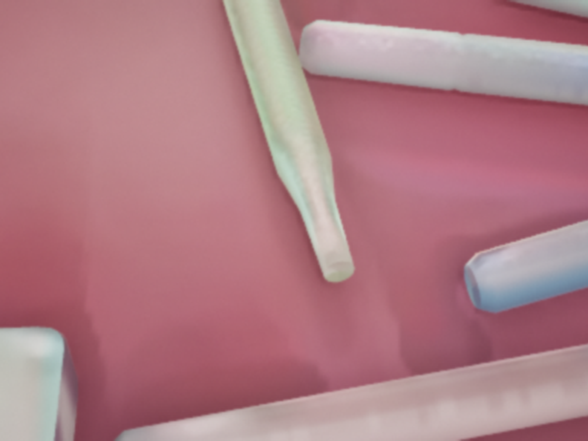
Determine whether the pale green rod at column 259, row 49 is positioned at a distance of less than 10 centimetres from the camera.
Answer: no
Depth difference? the white rod at column 409, row 51 vs. the spot at column 386, row 420. Measure in cm. Roughly is fine. Don't use digits.
Answer: six centimetres
Tell me if the spot at column 340, row 392 is nearer to the camera than 20 centimetres.
Answer: no
Would you say the spot at column 545, row 394 sits under 13 centimetres away from the camera?
Answer: no
Is the spot at column 454, row 377 nearer to the camera than the spot at column 305, row 97, or the other way round?
Answer: the spot at column 454, row 377
